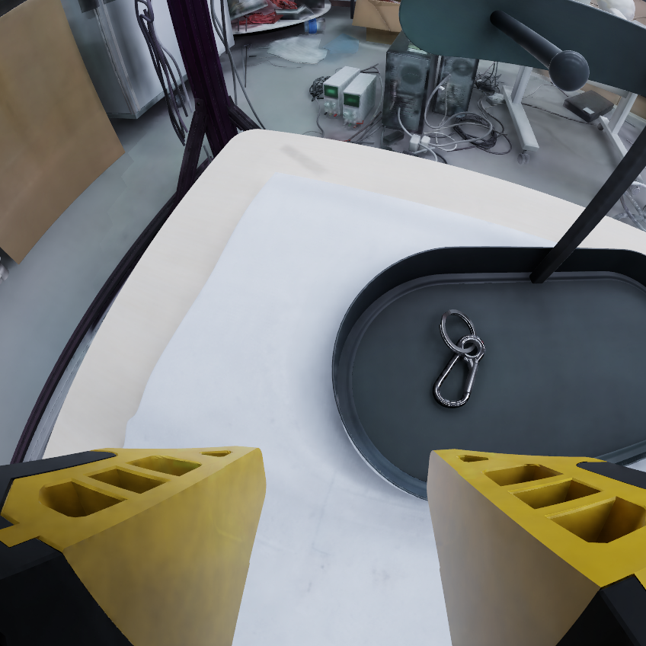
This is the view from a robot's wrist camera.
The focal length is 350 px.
(1) Is the gripper pointing at the spot at 270,506 tightly enough, meaning within 4.6 centimeters? True or false?
Solution: false
(2) The gripper should point straight at the spot at 383,631. How far must it move in each in-plane direction? In cm, please.
Solution: right 1.7, then down 15.4
(3) I need the distance between the fingertips and the spot at 143,354. In cm, please. Number only.
Solution: 22.3
(4) how far ahead along the gripper direction is the black oval tray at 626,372
In cm, please. Number only.
Solution: 12.2
